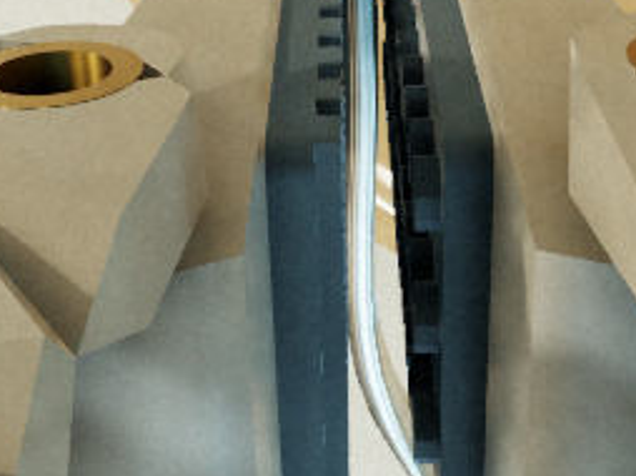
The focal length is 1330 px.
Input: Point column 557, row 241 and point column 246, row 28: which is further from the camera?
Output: point column 246, row 28
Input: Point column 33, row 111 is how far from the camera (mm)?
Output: 40
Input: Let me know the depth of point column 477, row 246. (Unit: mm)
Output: 54
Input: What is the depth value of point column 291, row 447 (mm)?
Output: 59
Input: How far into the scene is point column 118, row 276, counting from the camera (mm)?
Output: 33
